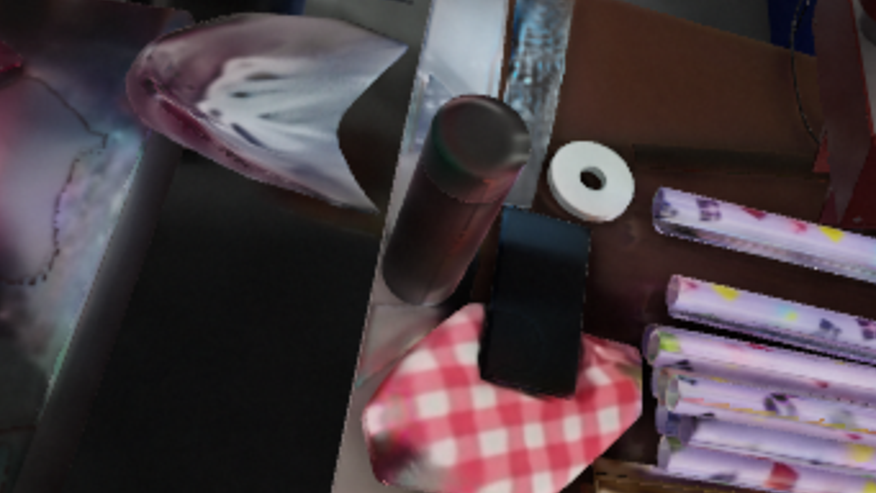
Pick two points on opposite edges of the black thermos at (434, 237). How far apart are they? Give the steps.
True size ≈ 6.1 cm
Opposite edges: (396, 222), (474, 253)
Size in pixels = sqrt((474 - 396)^2 + (253 - 222)^2) = 84 px
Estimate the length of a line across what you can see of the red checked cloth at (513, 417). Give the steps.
True size ≈ 17.4 cm
Opposite edges: (388, 373), (603, 449)
Size in pixels = sqrt((603 - 388)^2 + (449 - 373)^2) = 228 px
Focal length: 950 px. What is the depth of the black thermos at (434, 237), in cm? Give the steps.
Depth = focal length * true size / size in pixels = 950 * 6.1 / 84 = 69.0 cm
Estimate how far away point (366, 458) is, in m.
0.676
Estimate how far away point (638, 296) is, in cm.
81.6
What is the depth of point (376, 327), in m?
0.732
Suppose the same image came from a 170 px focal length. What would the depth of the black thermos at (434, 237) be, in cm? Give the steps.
Depth = focal length * true size / size in pixels = 170 * 6.1 / 84 = 12.3 cm
